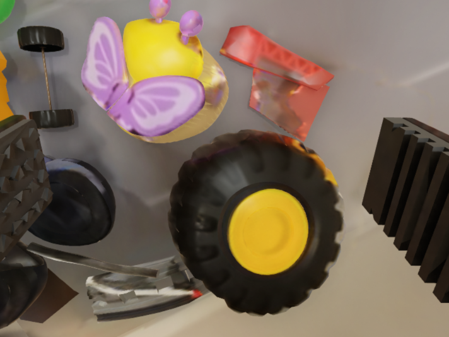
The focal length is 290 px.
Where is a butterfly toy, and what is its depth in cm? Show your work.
Pixel: (142, 75)
Opposite edges: (130, 22), (181, 140)
Apparent size = √((181 − 130)² + (140 − 22)²) = 129 px
Real size ≈ 5.6 cm
Depth = focal length × real size / apparent size = 290 × 5.6 / 129 = 12.6 cm
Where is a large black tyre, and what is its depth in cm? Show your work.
Pixel: (289, 229)
Opposite edges: (191, 157), (326, 278)
Apparent size = √((326 − 191)² + (278 − 157)²) = 181 px
Real size ≈ 8.5 cm
Depth = focal length × real size / apparent size = 290 × 8.5 / 181 = 13.6 cm
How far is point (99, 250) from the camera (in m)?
0.158
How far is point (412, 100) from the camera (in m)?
0.177
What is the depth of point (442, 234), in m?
0.050
